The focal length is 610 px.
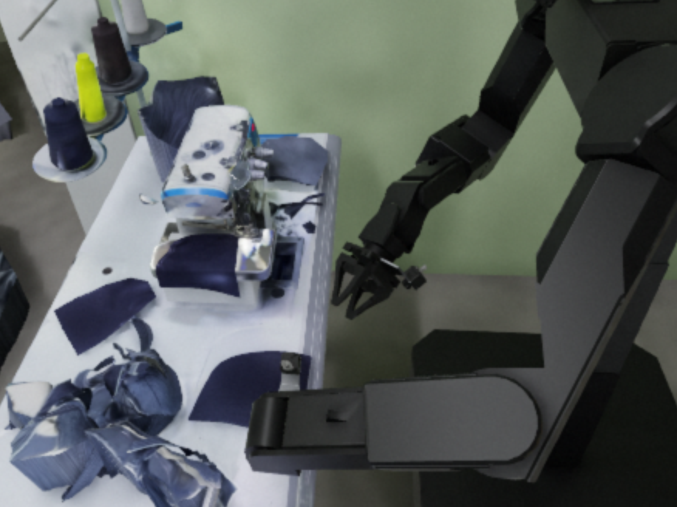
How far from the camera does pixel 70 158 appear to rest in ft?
3.335

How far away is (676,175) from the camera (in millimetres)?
650

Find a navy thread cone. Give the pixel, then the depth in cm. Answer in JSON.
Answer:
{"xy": [71, 146], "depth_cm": 100.2}

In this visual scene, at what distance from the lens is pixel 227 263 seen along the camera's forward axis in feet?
3.459

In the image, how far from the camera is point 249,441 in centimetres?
70.6

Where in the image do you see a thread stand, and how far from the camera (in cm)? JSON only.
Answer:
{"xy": [113, 116], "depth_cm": 114.9}

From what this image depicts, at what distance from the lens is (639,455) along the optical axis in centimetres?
147.8

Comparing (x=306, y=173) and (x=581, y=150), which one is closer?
(x=581, y=150)

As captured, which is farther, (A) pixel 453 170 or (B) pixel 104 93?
(B) pixel 104 93

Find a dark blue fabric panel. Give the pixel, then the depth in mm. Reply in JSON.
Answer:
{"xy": [101, 308], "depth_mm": 1128}

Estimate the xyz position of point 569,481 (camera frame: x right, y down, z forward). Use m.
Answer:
(0.496, 0.493, 1.433)

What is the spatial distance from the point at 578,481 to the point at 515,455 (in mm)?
977

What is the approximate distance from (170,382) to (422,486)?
705 mm

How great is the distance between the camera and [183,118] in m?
1.396

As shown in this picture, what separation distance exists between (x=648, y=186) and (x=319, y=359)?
1.962 ft

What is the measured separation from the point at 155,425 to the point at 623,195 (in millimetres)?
713

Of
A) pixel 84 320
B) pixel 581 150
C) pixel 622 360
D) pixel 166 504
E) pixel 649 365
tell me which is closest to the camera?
pixel 581 150

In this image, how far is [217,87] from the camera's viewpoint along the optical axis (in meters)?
1.540

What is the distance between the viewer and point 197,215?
1.043 metres

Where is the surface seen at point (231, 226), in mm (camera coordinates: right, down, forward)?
(-196, -49, 1094)
